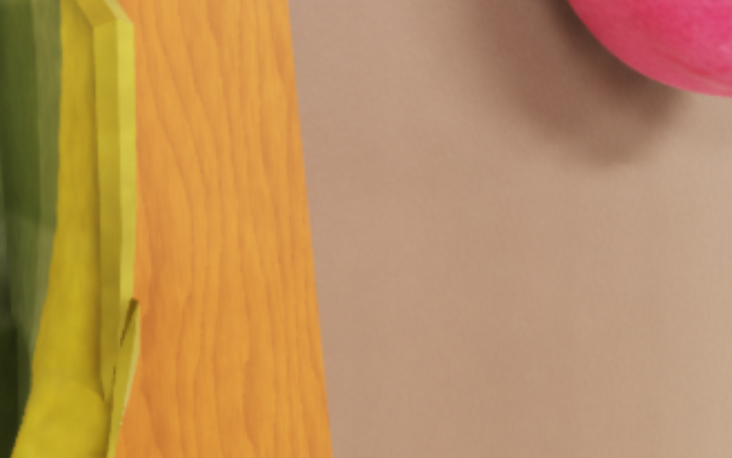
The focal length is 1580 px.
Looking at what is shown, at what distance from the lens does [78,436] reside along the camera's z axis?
159 millimetres

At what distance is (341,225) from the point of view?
435 millimetres

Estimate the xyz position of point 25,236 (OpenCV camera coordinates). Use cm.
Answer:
(-4.0, 0.1, 18.5)

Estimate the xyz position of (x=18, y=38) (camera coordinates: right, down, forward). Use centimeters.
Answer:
(-4.0, -2.2, 18.2)

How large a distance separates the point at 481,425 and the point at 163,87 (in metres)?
0.288

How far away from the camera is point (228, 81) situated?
241mm

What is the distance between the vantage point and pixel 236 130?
24.3 cm

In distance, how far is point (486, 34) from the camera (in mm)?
491

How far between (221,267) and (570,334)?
31.5 cm

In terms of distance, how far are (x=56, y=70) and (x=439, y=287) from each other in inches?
12.49

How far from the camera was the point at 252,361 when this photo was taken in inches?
9.80

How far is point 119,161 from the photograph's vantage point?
0.153 meters

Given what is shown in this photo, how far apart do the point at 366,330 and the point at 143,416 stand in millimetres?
220

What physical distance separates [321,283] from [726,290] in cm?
26.2

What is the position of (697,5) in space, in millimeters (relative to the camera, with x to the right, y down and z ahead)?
(93, -64, 464)

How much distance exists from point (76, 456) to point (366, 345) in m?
0.290

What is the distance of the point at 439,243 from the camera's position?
0.475 meters

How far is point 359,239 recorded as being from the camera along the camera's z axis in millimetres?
442
